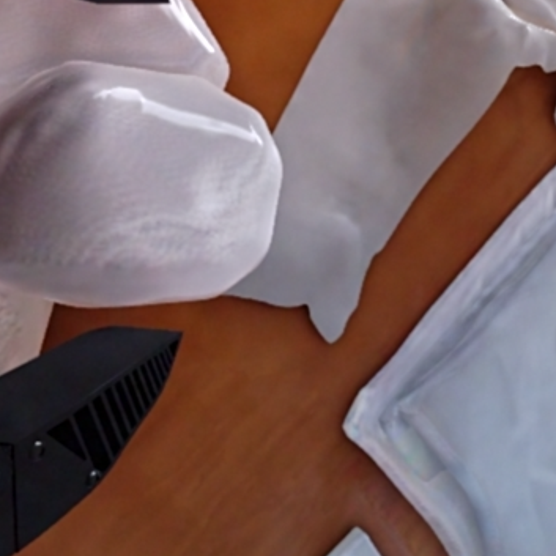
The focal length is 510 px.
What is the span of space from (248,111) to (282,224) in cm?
10.1

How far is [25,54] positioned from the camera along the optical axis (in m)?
0.195

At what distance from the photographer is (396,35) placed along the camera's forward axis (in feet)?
0.979

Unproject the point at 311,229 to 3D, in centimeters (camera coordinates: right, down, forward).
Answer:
(2.2, -3.0, 29.7)

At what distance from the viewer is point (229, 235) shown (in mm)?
186

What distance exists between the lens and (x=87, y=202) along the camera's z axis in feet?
0.508

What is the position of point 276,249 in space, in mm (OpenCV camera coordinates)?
(3, -18, 291)

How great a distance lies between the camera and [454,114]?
1.005ft

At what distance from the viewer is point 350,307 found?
0.324 m

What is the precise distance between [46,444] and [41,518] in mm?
15

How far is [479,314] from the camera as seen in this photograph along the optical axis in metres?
0.357

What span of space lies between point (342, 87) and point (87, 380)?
228 millimetres

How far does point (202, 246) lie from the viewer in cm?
18.0

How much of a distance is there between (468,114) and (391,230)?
9.3 centimetres

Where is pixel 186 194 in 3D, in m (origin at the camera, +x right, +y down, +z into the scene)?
(-0.027, -0.028, 0.172)

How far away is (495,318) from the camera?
0.343m
